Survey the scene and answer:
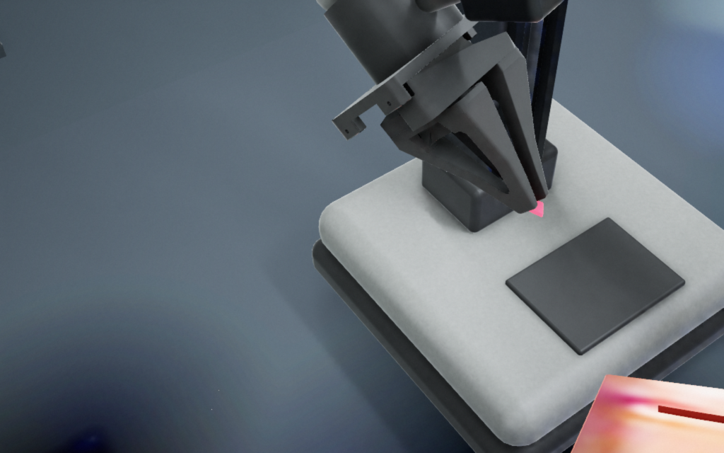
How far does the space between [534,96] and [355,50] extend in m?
0.807

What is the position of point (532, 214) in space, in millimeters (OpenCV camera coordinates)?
(250, -18, 1373)

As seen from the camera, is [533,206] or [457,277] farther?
[457,277]

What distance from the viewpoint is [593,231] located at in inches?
52.70

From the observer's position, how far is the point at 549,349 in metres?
1.218

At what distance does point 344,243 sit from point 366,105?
3.006 feet

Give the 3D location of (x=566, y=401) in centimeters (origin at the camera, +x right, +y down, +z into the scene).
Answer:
(26.0, 22.3, 118.7)

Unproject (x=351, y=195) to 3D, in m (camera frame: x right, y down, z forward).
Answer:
(-0.016, -0.047, 1.413)

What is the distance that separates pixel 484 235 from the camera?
1348 mm

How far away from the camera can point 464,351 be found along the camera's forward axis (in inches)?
48.16

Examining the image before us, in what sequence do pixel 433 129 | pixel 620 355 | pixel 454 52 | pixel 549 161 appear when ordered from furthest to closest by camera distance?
pixel 549 161 > pixel 620 355 > pixel 433 129 > pixel 454 52

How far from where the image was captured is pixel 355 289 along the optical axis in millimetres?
1404

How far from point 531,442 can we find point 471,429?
0.307ft

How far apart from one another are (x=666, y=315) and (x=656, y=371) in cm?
9.7

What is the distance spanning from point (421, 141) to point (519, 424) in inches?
29.65

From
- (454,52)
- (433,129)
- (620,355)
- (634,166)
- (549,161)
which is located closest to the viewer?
(454,52)

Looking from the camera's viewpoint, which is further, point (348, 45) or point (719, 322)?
point (719, 322)

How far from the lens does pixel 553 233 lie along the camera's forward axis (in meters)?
1.346

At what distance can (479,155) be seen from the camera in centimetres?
51.2

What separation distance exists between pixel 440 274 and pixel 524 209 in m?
0.814

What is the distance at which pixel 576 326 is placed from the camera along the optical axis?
123.1cm

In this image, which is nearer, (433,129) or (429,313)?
(433,129)

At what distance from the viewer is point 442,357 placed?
124.2cm
